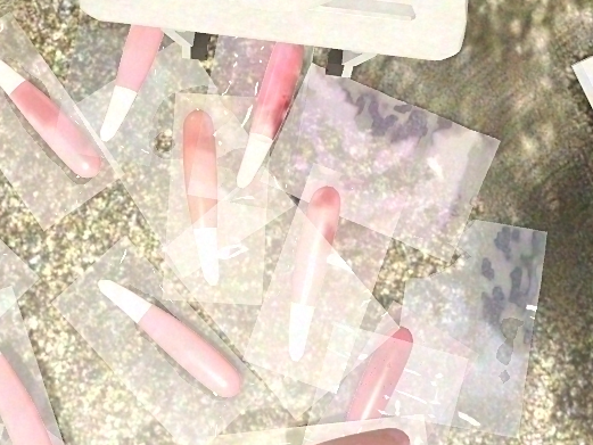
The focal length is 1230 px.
(1) need distance point (x=499, y=69) to the filled bag at (x=24, y=96)
[a] 276 millimetres
[b] 531 millimetres
Solution: [a]
(2) need distance point (x=494, y=58) to point (x=329, y=6)
[a] 98 millimetres
[b] 151 millimetres
Solution: [b]
(3) need distance point (x=365, y=67) to point (x=398, y=255)
[a] 112 millimetres
[b] 72 millimetres
Solution: [a]
(4) need distance point (x=394, y=89) to point (x=71, y=409)
[a] 122 millimetres
[b] 178 millimetres
[c] 261 millimetres
Solution: [c]
(5) Range to the filled bag at (x=24, y=96)?
[a] 2430 millimetres
[b] 1299 millimetres
[c] 694 millimetres
[d] 371 millimetres
Solution: [c]
(6) How far into the scene is point (x=499, y=69), counting from the camera?
[a] 2918 millimetres
[b] 1454 millimetres
[c] 724 millimetres
Solution: [c]
(7) In this picture, how far from the camera is point (x=494, y=58)?
[a] 352 millimetres
[b] 725 millimetres
Solution: [b]
(8) Can you tell how far point (x=365, y=67) is from the camera?
[a] 721 millimetres
[b] 191 millimetres
[c] 463 millimetres
[d] 298 millimetres
Solution: [a]
